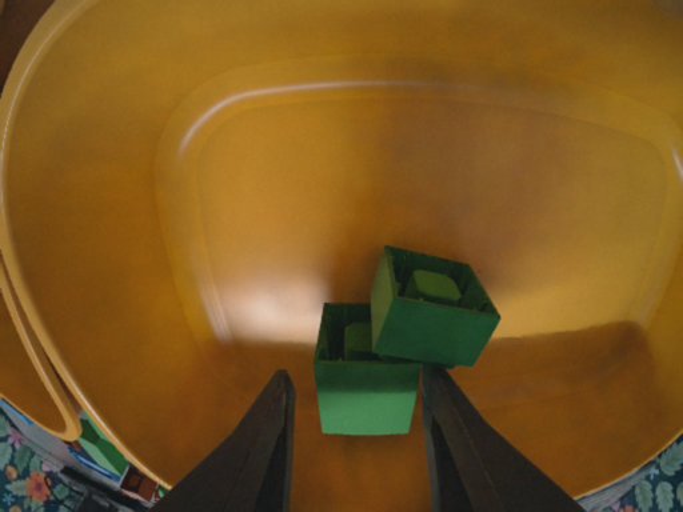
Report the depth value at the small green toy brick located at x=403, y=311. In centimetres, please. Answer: about 8 cm
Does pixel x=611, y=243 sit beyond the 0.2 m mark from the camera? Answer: no
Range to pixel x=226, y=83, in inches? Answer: about 3 in
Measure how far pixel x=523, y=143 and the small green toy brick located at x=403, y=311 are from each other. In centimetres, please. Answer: about 7 cm
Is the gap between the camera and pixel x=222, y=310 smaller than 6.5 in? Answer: yes
